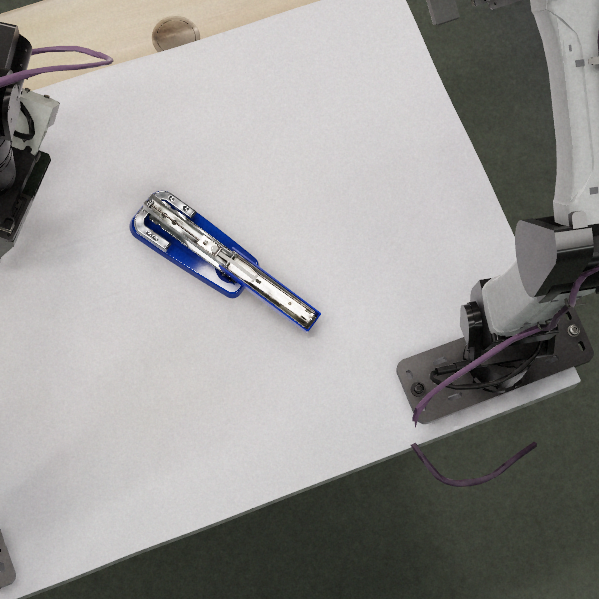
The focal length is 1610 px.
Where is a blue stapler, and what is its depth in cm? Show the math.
Pixel: (228, 263)
Edge pixels: (141, 206), (310, 328)
Span in pixels = sqrt((310 - 141)^2 + (328 - 206)^2) = 208 px
Physical span: about 21.2 cm
Depth = focal length * physical span / span in pixels = 1610 * 21.2 / 208 = 164.1 cm
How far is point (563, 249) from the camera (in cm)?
120.7
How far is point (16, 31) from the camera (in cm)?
147.0
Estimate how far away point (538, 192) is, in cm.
243.0
